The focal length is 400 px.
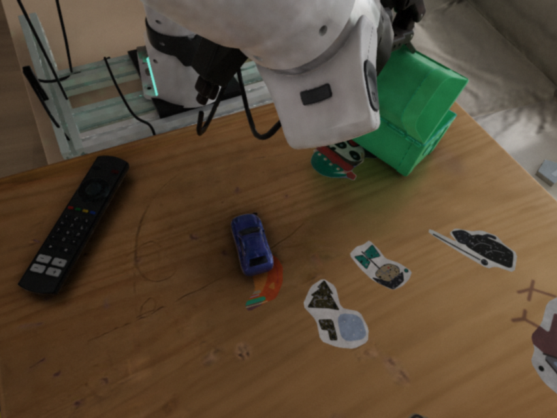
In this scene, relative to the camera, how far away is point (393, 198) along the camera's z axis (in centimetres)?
46.9

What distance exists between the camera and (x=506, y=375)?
36.0 centimetres

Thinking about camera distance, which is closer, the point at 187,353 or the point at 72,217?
the point at 187,353

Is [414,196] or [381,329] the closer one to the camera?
[381,329]

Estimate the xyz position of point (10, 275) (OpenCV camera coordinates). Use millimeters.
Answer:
(-254, 64, 394)

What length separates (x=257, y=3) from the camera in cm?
17.4

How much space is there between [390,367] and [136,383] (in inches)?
8.75

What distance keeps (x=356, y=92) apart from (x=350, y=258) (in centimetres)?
21.7

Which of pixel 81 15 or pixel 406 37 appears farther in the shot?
pixel 81 15

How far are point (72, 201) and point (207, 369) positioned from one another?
223mm

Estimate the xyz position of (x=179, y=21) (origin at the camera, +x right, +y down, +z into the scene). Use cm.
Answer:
(-4.5, -8.5, 18.5)

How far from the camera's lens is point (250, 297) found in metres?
0.392

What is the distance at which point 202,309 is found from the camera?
0.383 m

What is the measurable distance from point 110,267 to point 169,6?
299mm

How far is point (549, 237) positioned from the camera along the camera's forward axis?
0.448 metres

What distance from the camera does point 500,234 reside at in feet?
1.469

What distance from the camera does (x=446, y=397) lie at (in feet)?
1.142
